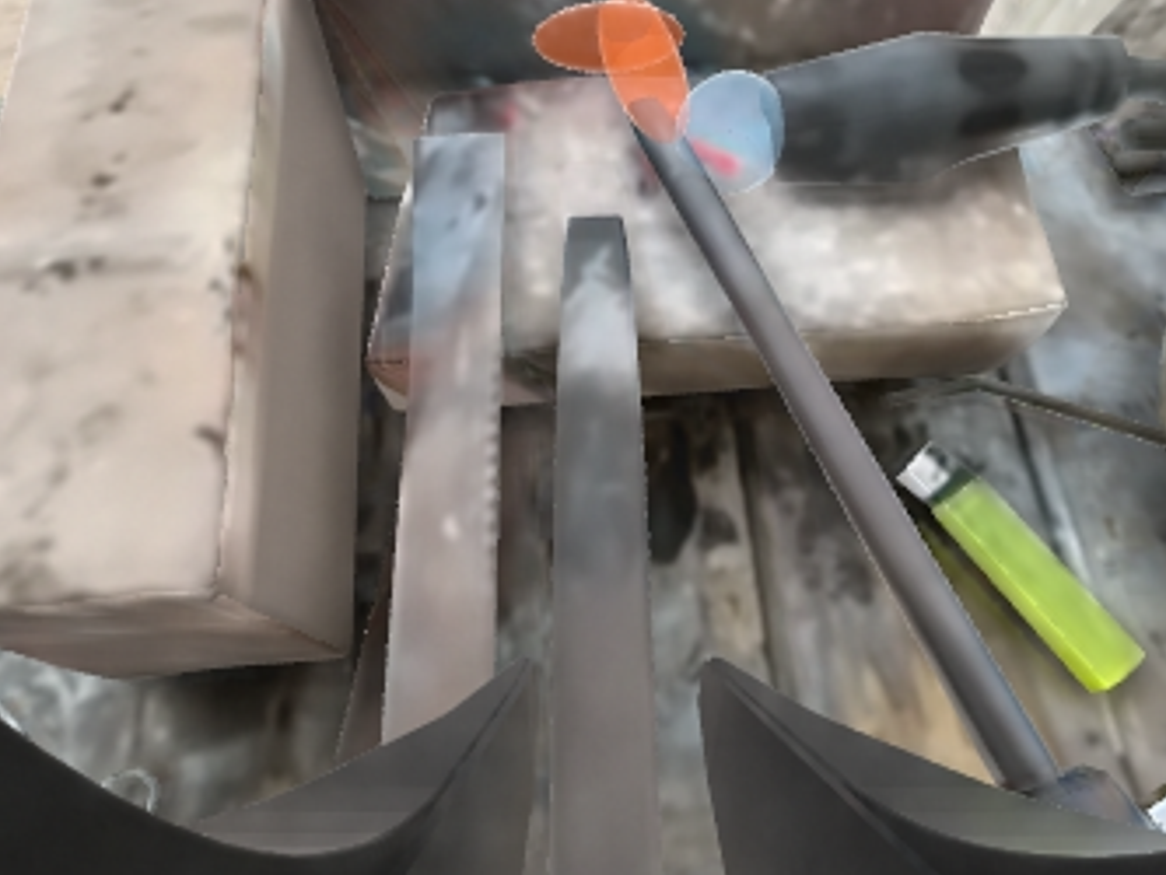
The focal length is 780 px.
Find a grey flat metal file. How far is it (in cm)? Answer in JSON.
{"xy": [604, 491], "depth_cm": 17.8}
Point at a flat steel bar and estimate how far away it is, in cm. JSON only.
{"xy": [463, 596], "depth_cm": 16.8}
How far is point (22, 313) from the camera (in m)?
0.15
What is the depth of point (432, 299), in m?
0.20
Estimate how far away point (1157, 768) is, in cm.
21.6
